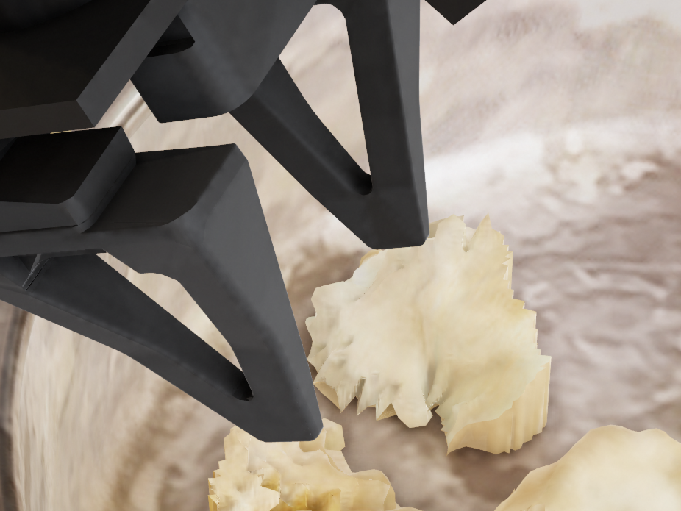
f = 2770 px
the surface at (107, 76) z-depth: 44.7 cm.
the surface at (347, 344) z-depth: 66.4 cm.
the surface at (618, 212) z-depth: 70.2 cm.
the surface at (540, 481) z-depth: 60.2 cm.
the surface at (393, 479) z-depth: 64.9 cm.
